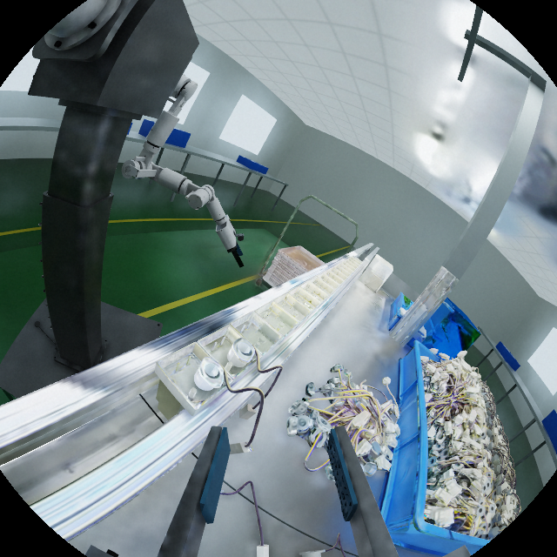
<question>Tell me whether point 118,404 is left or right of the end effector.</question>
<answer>Left.</answer>
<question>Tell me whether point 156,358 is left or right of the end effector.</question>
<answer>Left.</answer>
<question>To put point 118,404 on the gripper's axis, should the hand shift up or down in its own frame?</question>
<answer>Down.</answer>
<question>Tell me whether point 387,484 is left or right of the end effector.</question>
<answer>Right.</answer>
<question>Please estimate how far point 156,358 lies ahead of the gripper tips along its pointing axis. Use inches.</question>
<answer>Around 3.1 inches.</answer>
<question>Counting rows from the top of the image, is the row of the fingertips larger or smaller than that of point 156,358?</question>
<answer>Larger.</answer>
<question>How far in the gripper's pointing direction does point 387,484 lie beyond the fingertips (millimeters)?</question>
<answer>Around 125 millimeters.</answer>
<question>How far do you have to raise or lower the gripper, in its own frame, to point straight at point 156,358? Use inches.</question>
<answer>Up by 0.4 inches.</answer>
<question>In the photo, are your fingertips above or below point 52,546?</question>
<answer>Above.</answer>
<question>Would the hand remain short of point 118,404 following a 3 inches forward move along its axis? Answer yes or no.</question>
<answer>No.</answer>
